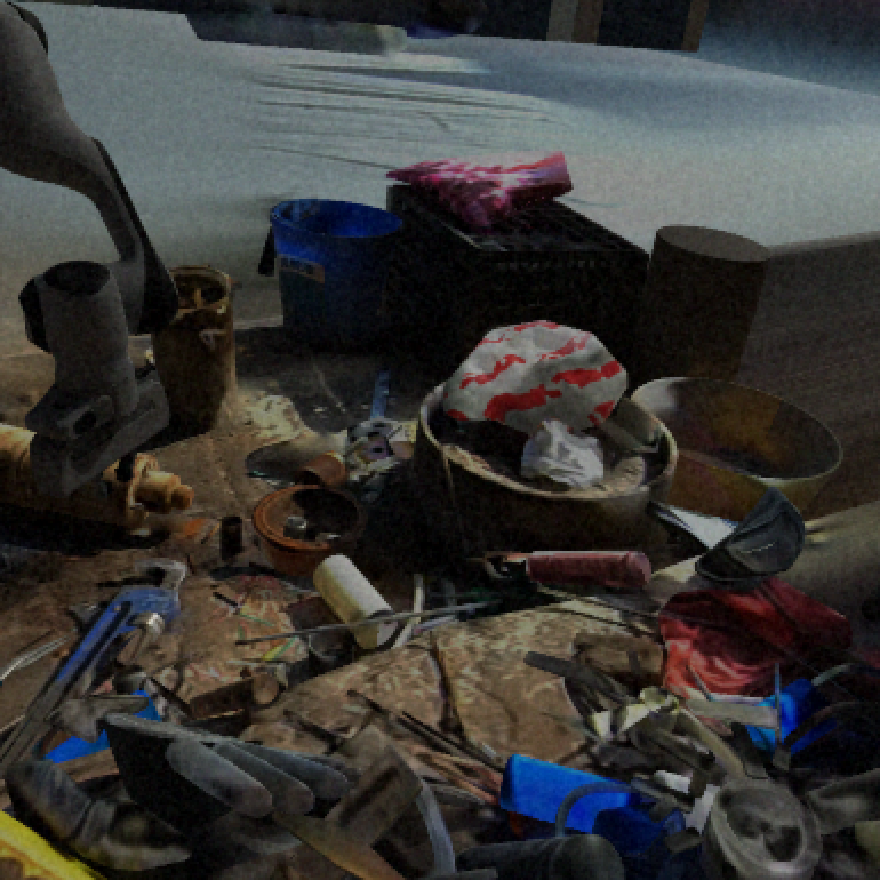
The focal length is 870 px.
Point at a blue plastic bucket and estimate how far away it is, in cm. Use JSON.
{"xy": [341, 291], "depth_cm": 181.3}
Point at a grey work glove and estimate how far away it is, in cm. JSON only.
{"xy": [220, 769], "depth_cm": 58.5}
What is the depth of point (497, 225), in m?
1.824
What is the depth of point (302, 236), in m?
1.737
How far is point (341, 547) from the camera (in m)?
1.167
